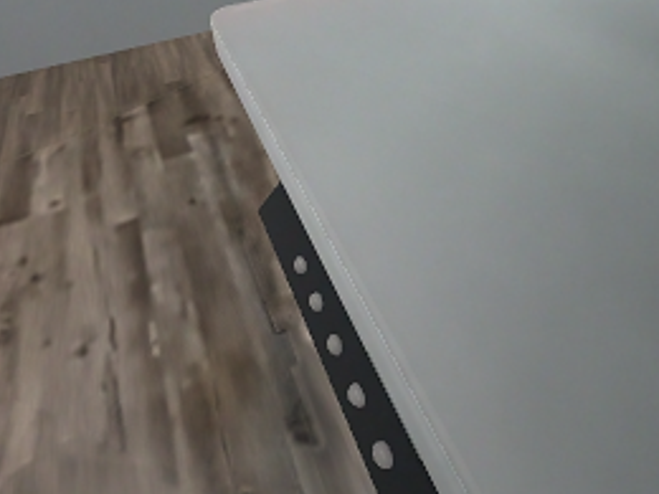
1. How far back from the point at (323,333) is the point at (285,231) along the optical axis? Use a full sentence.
The point at (285,231) is farther from the camera than the point at (323,333) by 2.6 centimetres.
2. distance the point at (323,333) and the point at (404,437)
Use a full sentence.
A string stretched from the point at (323,333) to the point at (404,437) would measure 4.6 centimetres.
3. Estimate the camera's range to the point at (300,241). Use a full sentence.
The point at (300,241) lies at roughly 18.0 centimetres from the camera.
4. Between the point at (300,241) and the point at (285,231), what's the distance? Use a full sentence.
Between the point at (300,241) and the point at (285,231), the distance is 1.4 centimetres.
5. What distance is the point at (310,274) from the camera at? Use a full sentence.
The point at (310,274) has a depth from the camera of 17.2 centimetres.
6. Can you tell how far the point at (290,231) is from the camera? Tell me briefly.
The scene depth at the point at (290,231) is 18.7 centimetres.
